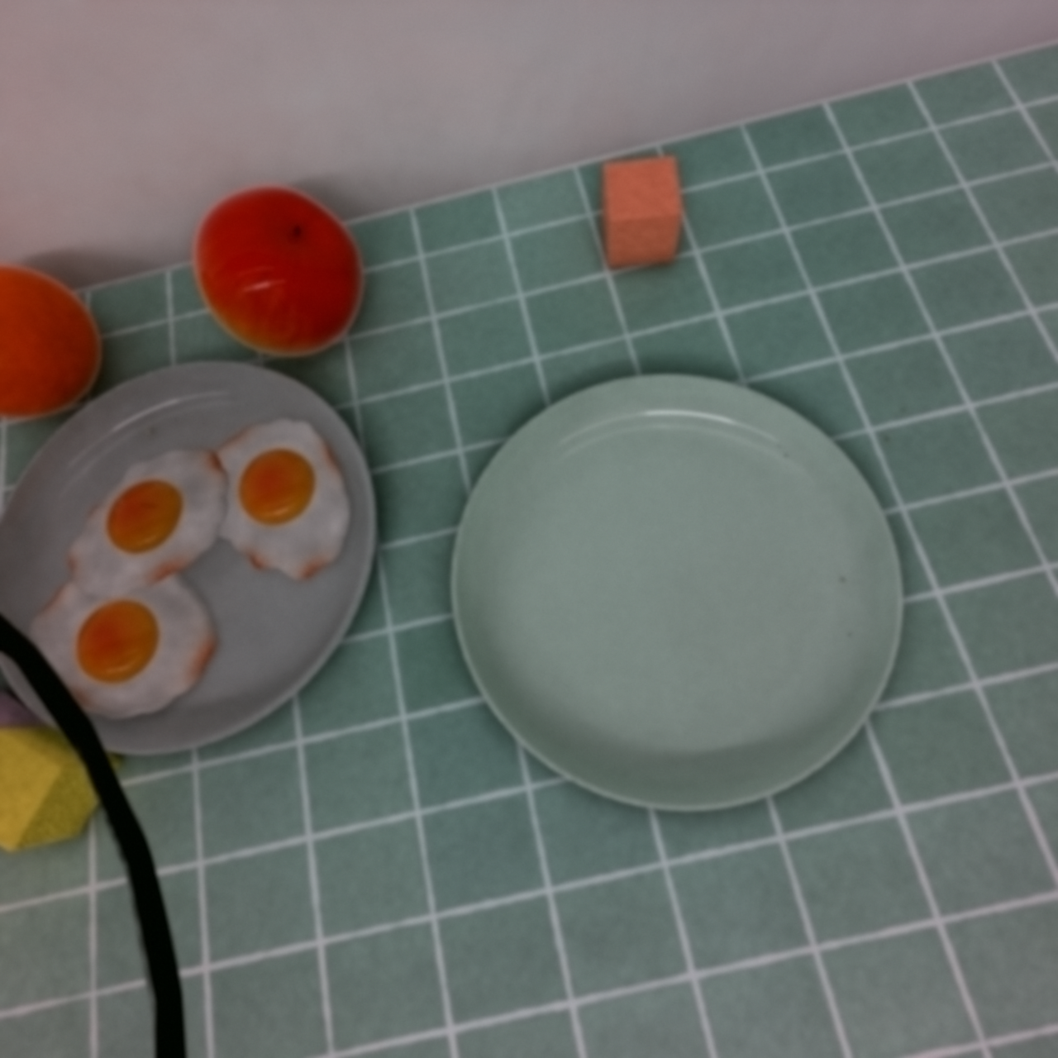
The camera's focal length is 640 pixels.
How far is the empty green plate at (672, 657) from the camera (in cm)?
26.1
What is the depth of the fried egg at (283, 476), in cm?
32.0
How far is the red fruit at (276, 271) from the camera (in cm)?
29.4
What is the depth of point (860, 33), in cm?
32.4
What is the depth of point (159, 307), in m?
0.353
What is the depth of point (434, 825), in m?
0.264
